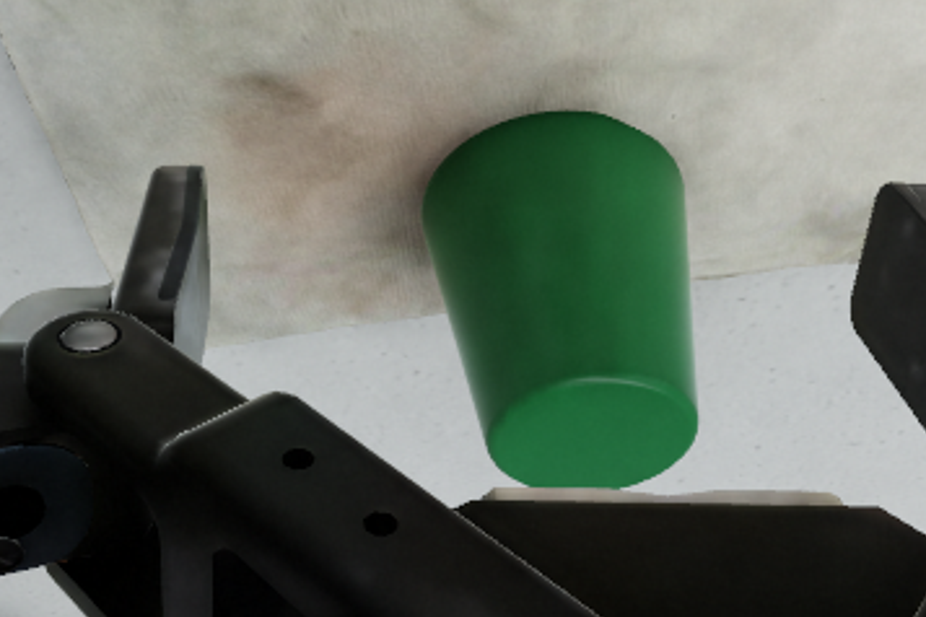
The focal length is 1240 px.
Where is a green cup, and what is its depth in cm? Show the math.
Position in the image: (605, 265)
Opposite edges: (446, 308), (692, 293)
Size in pixels = √((692 - 446)² + (308 - 293)²) = 246 px
Physical size ≈ 6.5 cm
Depth = focal length × physical size / size in pixels = 1240 × 6.5 / 246 = 32.8 cm
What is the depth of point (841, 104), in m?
0.349
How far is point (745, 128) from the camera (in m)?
0.350
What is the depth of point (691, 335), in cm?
31.9
